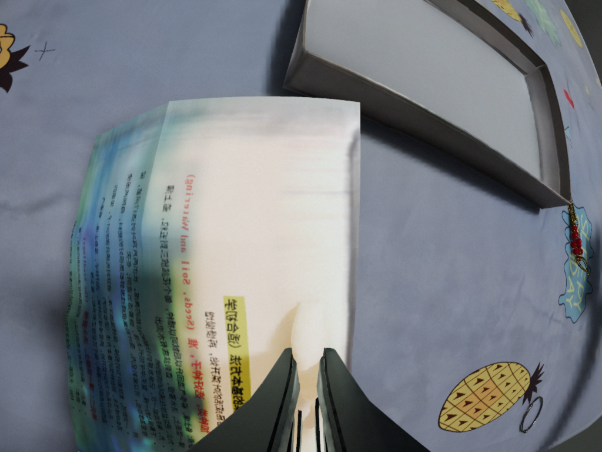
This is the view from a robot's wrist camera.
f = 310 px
<question>hmm, the red bead hair clip at x=577, y=250... left of my hand or right?</question>
<answer>right</answer>
<question>How far must the jaws travel forward to reach the level of the red bead hair clip at x=577, y=250 (inches)? No need to be exact.</question>
<answer>7</answer>
